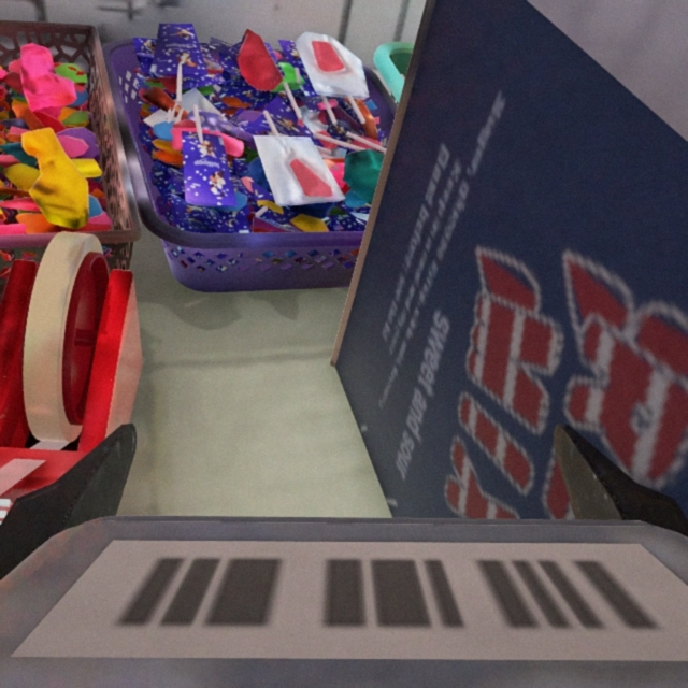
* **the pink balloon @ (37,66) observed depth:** 467 mm
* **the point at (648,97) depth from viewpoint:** 170 mm
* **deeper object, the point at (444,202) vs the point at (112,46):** The point at (112,46)
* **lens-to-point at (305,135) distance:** 467 mm
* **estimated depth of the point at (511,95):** 218 mm
